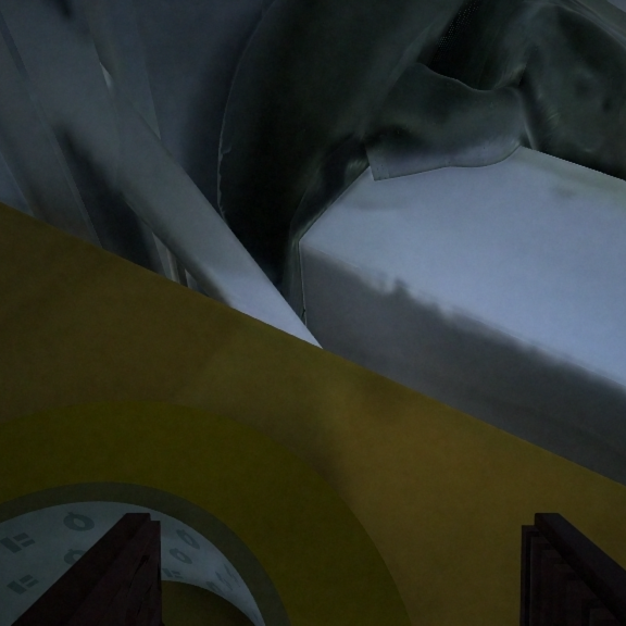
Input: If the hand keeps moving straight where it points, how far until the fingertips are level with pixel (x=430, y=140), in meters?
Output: About 0.261 m along the axis.
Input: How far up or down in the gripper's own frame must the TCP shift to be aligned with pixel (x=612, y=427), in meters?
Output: It's 0.023 m down in the gripper's frame.
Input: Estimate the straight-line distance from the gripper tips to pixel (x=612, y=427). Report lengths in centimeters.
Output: The fingertips are 23.3 cm from pixel (x=612, y=427).
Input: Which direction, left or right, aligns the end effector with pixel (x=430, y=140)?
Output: Right, no doubt.
